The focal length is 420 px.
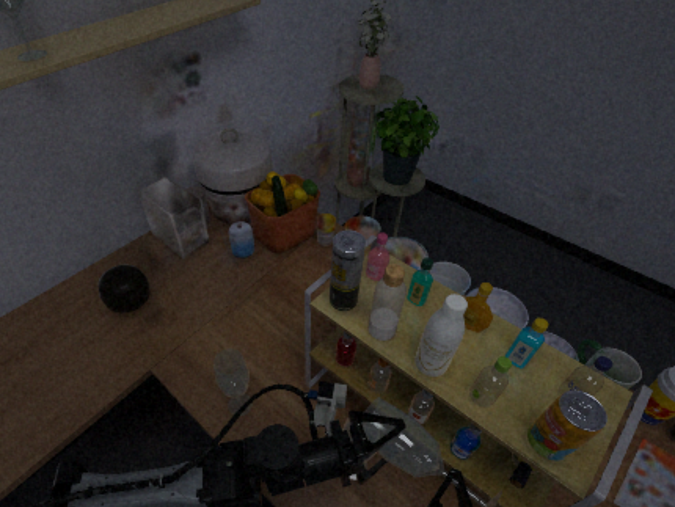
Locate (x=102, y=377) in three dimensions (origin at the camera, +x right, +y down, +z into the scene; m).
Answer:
(-0.610, 0.323, 0.995)

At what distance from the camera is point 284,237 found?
4.291 feet

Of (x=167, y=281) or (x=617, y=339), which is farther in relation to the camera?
(x=617, y=339)

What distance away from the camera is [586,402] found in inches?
22.09

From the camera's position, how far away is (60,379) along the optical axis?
3.222 ft

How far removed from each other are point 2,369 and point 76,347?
0.187m

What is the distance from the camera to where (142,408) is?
1.698 meters

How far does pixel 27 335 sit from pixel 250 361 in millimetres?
645

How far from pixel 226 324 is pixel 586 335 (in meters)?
1.820

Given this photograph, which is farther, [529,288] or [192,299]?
[529,288]

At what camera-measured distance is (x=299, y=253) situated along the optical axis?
1.361 meters

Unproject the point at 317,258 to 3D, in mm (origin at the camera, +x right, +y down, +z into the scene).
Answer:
(-72, 21, 1350)

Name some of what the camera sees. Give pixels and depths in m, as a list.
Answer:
- printed can (561, 418): 0.548 m
- silver black drink can (344, 288): 0.718 m

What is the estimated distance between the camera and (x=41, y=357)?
3.355 ft

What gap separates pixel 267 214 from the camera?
1.250m

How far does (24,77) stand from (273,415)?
891 millimetres

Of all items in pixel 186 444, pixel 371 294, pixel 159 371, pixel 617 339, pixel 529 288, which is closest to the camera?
pixel 371 294

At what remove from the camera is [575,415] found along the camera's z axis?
547mm
